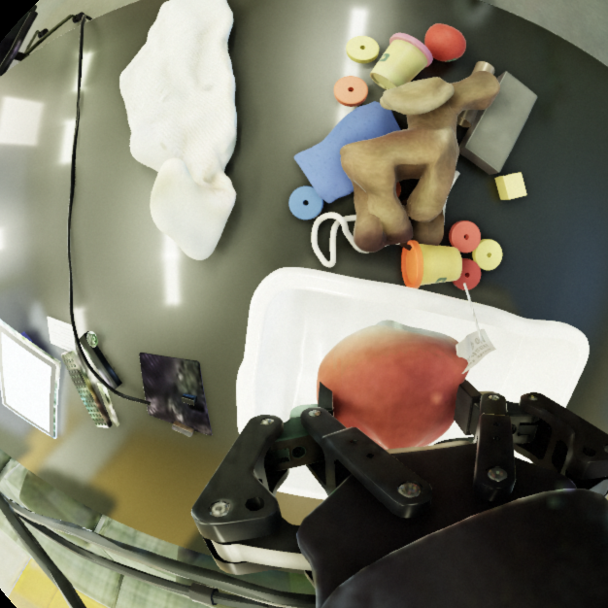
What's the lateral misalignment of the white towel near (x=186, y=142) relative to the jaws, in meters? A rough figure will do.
0.18 m left
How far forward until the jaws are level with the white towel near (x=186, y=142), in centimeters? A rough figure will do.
about 13 cm
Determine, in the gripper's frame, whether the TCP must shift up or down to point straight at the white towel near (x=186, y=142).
up
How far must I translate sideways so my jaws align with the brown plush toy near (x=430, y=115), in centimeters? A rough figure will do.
6 cm right
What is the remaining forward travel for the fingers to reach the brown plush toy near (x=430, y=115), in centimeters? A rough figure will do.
about 10 cm
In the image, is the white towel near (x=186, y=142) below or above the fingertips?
above
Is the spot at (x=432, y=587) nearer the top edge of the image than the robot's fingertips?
no
